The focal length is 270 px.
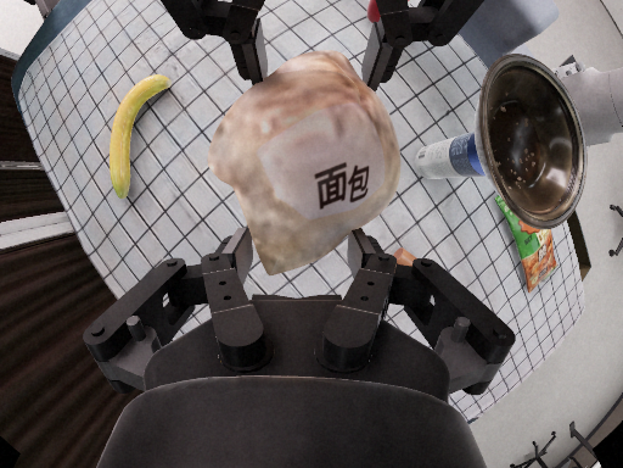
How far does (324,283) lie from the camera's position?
1.206 feet

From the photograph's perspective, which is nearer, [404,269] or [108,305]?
[404,269]

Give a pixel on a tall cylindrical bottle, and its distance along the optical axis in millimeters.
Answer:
[445,156], 257 millimeters

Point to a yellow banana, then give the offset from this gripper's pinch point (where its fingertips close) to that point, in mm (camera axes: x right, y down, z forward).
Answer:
(140, 93), offset (-233, -204, 134)

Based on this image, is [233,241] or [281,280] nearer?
[233,241]

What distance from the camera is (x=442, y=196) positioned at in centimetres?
35.2

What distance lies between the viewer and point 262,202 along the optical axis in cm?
13.7

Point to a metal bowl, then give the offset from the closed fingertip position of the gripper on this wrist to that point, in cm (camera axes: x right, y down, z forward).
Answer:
(533, 102), offset (19.5, -11.7, -0.1)

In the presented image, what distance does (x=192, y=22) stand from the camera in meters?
0.082

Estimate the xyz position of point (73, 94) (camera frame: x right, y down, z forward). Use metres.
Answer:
(-0.428, -0.250, 0.303)

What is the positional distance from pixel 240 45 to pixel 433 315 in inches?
5.79

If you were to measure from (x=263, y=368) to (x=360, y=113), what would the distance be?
0.108m

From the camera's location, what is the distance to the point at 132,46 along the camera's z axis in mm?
298

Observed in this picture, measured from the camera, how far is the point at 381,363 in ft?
0.200

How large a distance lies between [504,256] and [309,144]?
1.367 ft

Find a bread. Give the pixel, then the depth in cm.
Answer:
(306, 162), 11.9 cm

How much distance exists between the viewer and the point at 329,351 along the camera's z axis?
0.195 feet

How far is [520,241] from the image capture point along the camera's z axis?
346mm

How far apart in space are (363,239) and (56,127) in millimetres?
561

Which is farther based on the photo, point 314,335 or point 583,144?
point 583,144

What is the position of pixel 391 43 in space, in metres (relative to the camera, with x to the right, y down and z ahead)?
(0.036, -0.087, 0.098)
